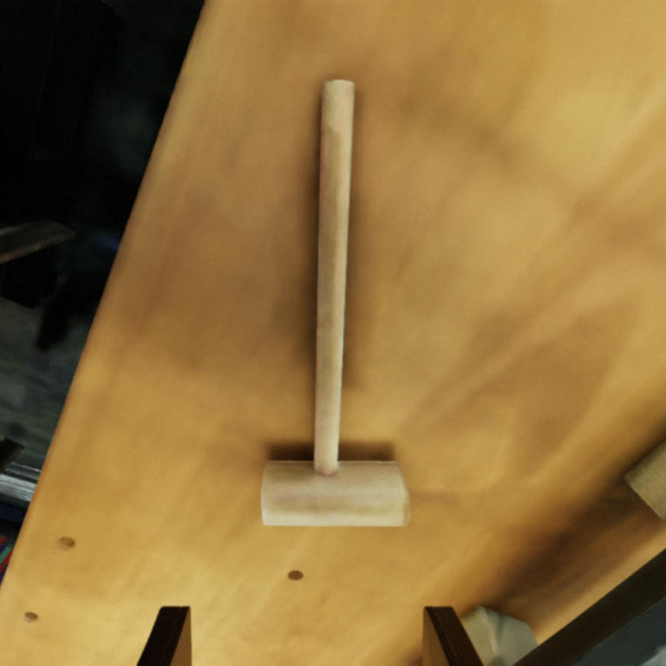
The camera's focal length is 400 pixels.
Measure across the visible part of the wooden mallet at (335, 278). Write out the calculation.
Real size ≈ 16.7 cm
Opposite edges: (335, 79), (335, 525)
Apparent size = 525 − 79 = 446 px
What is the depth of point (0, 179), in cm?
30.3
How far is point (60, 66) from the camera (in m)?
0.661
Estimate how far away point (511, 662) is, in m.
0.219
